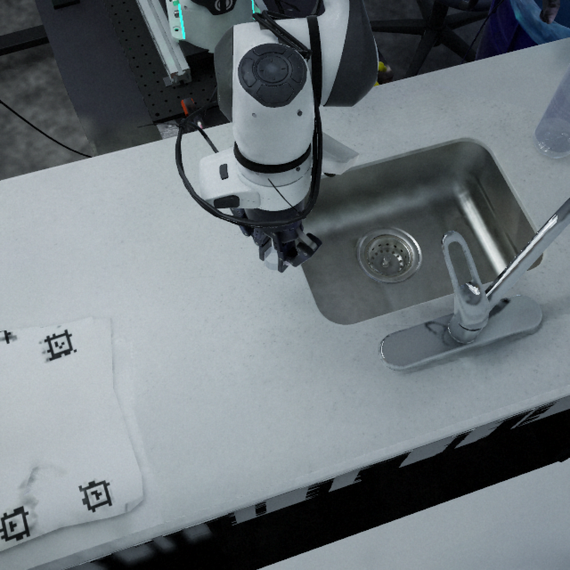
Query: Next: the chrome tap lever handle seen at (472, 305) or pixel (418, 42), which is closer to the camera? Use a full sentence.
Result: Looking at the chrome tap lever handle seen at (472, 305) and pixel (418, 42), the camera sits closer to the chrome tap lever handle seen at (472, 305).
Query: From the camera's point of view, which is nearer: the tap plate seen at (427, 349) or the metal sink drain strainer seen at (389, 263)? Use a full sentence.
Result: Out of the tap plate seen at (427, 349) and the metal sink drain strainer seen at (389, 263), closest to the camera is the tap plate.
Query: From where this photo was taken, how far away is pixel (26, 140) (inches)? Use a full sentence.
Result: Seen from the camera, pixel (26, 140) lies at a depth of 88.0 inches.
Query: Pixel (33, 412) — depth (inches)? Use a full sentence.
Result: The depth of pixel (33, 412) is 38.1 inches.
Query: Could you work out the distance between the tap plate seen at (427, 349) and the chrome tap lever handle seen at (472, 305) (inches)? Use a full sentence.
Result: The tap plate seen at (427, 349) and the chrome tap lever handle seen at (472, 305) sit about 4.1 inches from each other.
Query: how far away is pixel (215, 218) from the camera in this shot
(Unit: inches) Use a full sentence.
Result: The camera depth at pixel (215, 218) is 43.9 inches.
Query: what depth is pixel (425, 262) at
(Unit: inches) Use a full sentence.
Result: The range from the camera to pixel (425, 262) is 49.5 inches.
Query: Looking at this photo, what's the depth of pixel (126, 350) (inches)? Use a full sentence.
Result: The distance from the camera to pixel (126, 350) is 39.9 inches.
